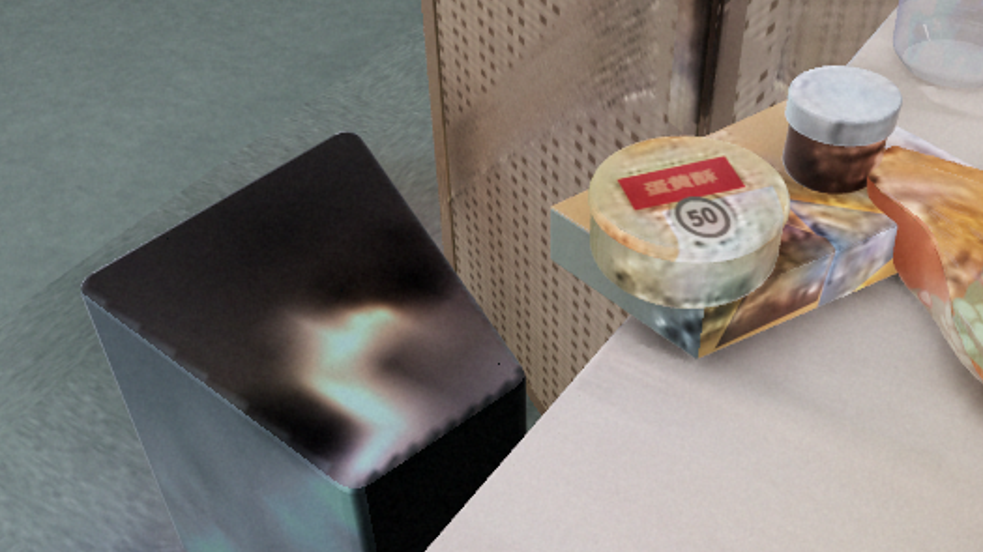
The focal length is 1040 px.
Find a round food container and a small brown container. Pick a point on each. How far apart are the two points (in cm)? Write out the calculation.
Round food container: at (645, 232), depth ≈ 34.3 cm
Small brown container: at (800, 156), depth ≈ 39.6 cm
Offset across the image ≈ 7.6 cm
Depth offset = 39.6 - 34.3 = 5.3 cm
Distance = sqrt(offset across the image^2 + depth offset^2) = sqrt(7.6^2 + 5.3^2) = 9.3 cm
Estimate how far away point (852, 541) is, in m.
0.316
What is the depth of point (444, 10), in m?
1.097
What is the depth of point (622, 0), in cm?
76.9
